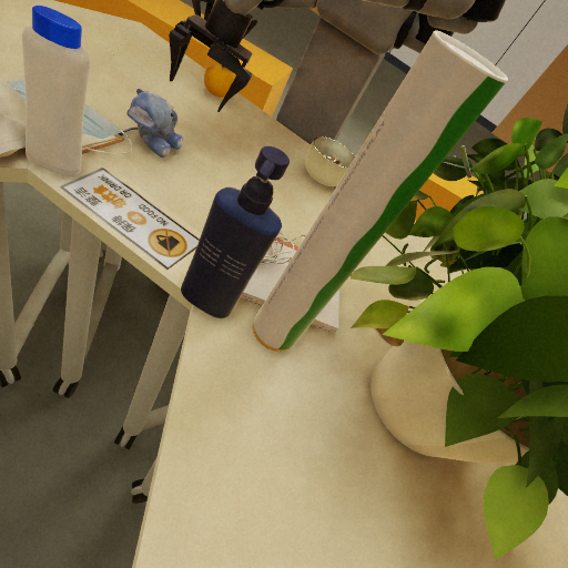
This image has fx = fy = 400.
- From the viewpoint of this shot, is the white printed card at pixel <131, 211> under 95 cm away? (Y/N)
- Y.
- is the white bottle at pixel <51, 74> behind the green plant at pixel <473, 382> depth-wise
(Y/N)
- Y.
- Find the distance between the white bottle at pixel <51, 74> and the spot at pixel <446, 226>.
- Approx. 48.7 cm.
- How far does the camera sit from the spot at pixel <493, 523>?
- Approx. 31.1 cm.
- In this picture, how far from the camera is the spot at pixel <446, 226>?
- Approx. 37.2 cm.
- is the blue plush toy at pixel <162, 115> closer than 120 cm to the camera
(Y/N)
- Y.
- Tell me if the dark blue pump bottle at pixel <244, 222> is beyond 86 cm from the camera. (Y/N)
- N.
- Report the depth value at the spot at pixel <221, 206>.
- Approx. 42.6 cm.
